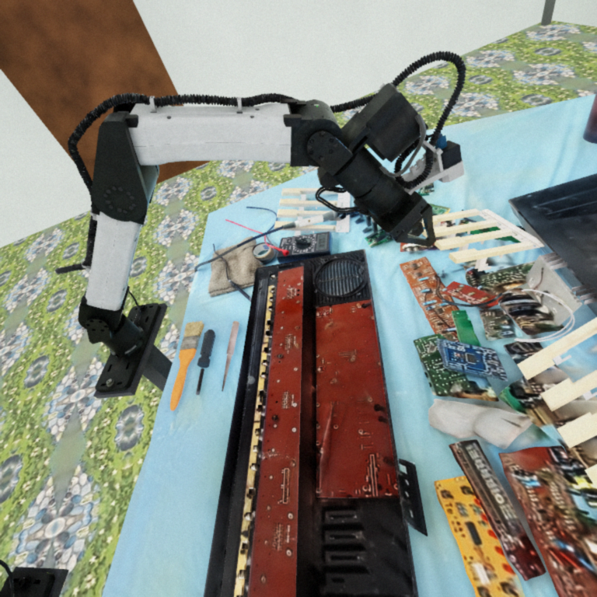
Check if the green circuit board at (439, 385) is closer to camera than the yellow circuit board at (461, 502).

no

Check if the surface at (330, 246) is closer to camera than the reddish-brown circuit board at (541, 476).

no

Check if the surface at (294, 277) is closer to camera than the open black keyboard case at (295, 484).

no

camera to the surface at (549, 483) distance pls
Reply in plain English.

Looking through the camera, the surface at (549, 483) is about 15.1 inches away.

Am I right that the surface at (452, 372) is closer to the camera than the surface at (308, 539), or not?

no

Work out how far the surface at (284, 482) is from the camera's viewpoint. Reply in plain English.

The distance from the camera to the surface at (284, 482) is 17.4 inches.

